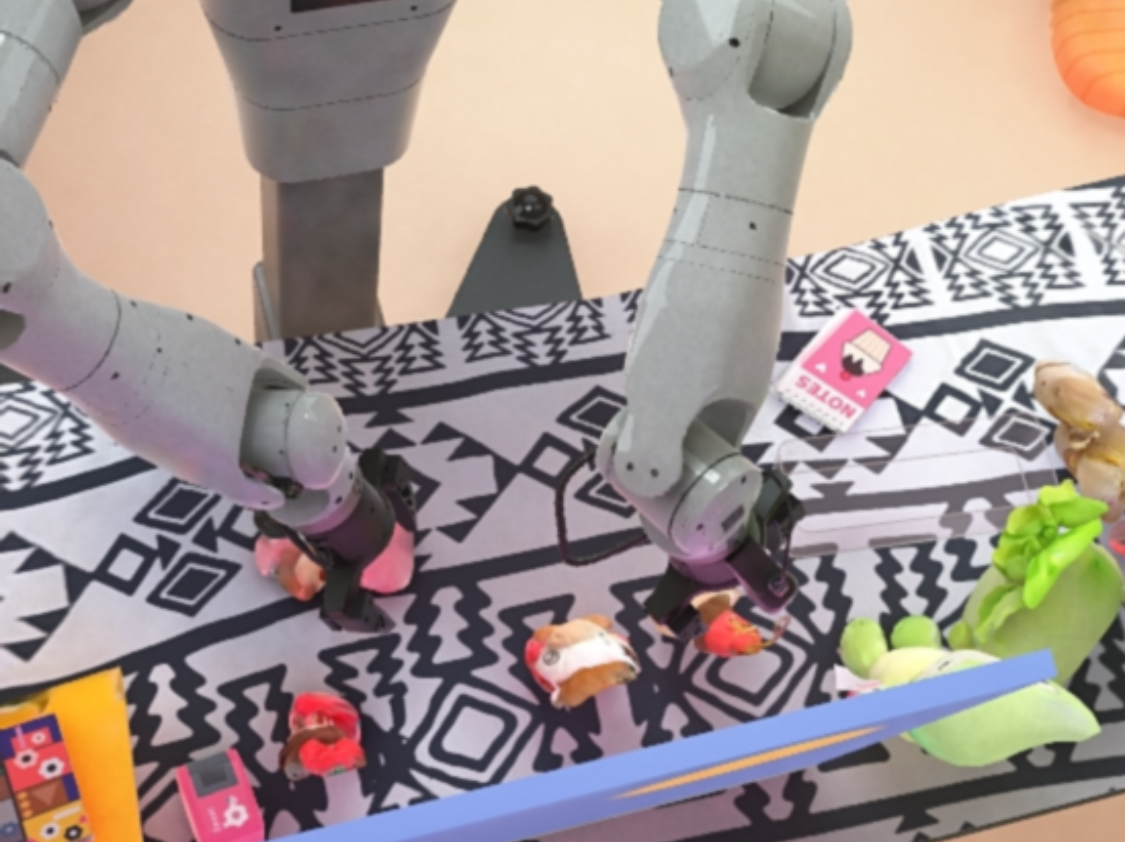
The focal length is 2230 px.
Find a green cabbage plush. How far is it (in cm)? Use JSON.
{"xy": [1021, 615], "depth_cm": 193.9}
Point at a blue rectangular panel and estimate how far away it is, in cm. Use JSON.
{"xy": [806, 730], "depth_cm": 136.2}
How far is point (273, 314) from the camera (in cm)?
224.7
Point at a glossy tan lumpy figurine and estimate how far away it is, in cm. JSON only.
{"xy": [1085, 433], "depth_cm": 212.2}
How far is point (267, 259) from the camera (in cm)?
220.1
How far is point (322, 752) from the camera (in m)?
1.825
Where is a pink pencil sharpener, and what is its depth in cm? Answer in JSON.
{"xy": [232, 804], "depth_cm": 182.1}
